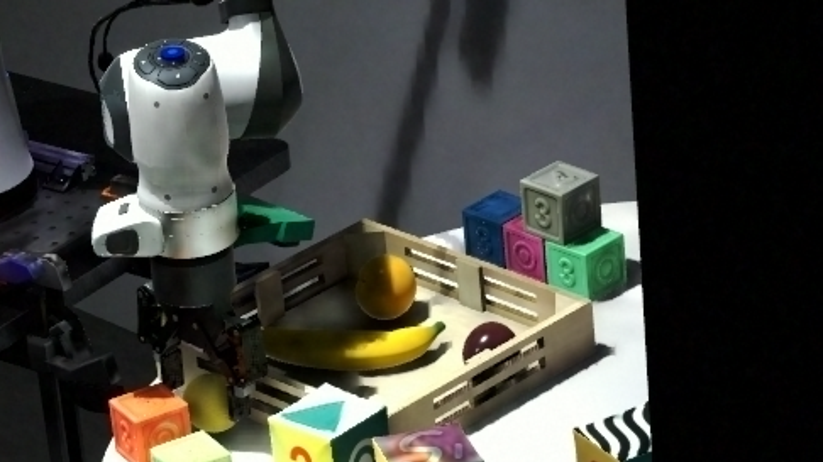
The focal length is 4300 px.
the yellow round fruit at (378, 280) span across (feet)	0.2
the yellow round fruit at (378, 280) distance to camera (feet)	13.2
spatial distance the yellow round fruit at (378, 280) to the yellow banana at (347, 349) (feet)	0.3
